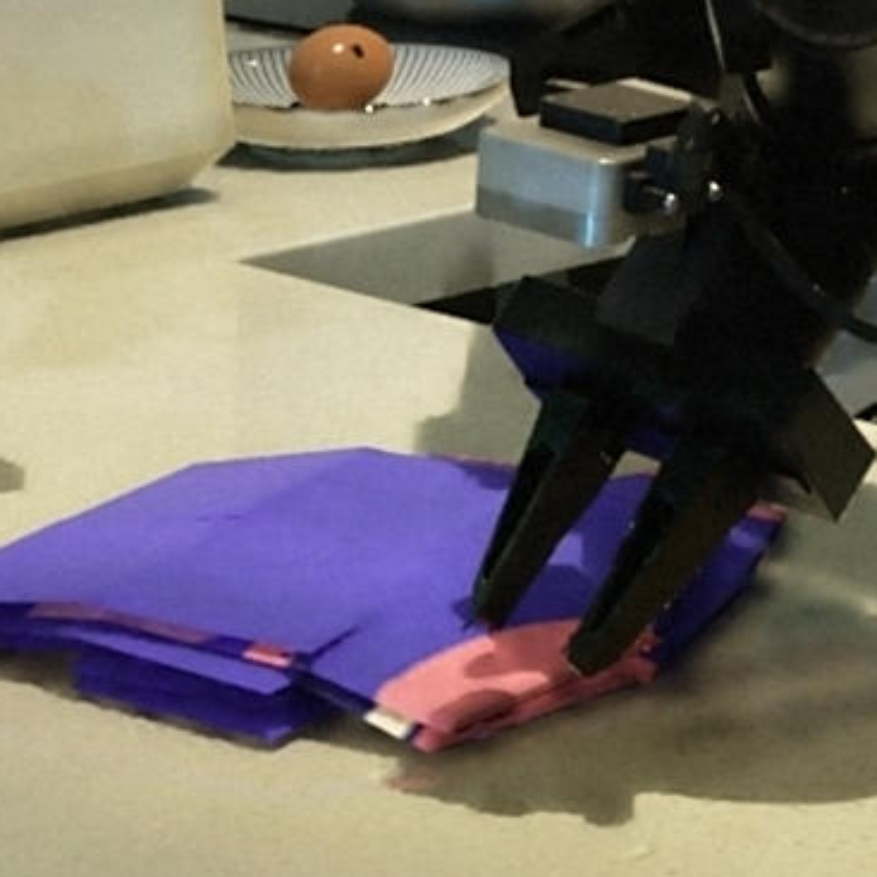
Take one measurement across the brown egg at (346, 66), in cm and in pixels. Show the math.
Physical size: about 5.5 cm
Edge pixels: (286, 66), (394, 66)
Apparent size = 394 - 286 = 108 px
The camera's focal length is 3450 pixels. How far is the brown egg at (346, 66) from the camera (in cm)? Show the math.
Depth = focal length * physical size / apparent size = 3450 * 5.5 / 108 = 175.7 cm
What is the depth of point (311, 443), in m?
1.21
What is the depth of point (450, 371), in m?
1.30
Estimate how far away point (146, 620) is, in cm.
96.9
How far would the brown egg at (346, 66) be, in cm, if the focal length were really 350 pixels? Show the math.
Depth = focal length * physical size / apparent size = 350 * 5.5 / 108 = 17.8 cm
